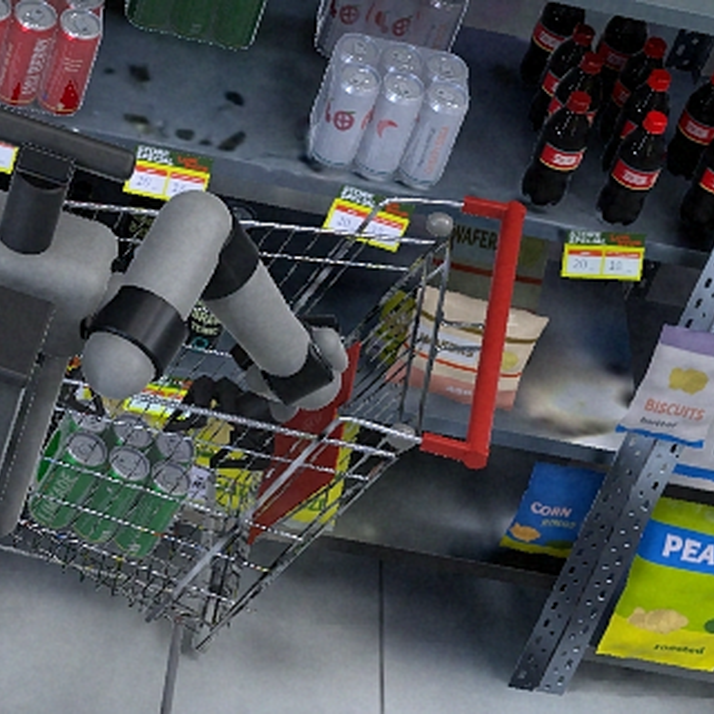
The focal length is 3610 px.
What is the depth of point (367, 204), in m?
4.64
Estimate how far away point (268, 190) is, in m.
5.17
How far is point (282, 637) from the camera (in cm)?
525.1
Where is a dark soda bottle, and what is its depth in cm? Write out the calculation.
Location: (632, 152)
Endpoints: (613, 158), (655, 176)
Size in pixels = √((655 - 613)² + (176 - 158)²) = 46 px
Physical size ≈ 5.8 cm
Distance from the camera = focal length · physical size / size in pixels = 3610 · 5.8 / 46 = 455.2 cm
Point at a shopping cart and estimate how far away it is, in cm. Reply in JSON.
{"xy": [284, 483], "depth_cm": 451.9}
